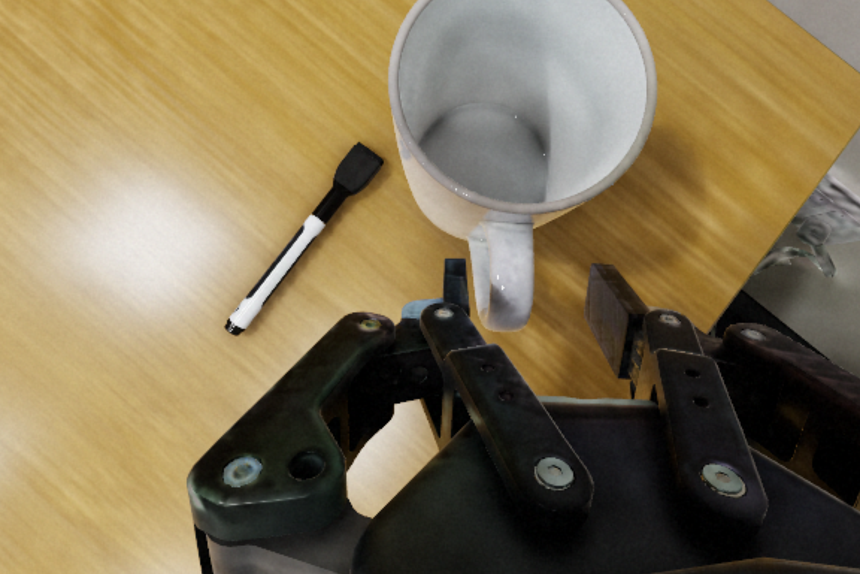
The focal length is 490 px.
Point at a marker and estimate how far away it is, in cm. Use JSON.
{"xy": [242, 314], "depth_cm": 25.6}
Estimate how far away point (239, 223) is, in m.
0.27
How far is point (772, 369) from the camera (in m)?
0.11
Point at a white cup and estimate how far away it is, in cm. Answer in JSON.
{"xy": [491, 54], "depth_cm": 22.7}
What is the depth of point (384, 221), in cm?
27.6
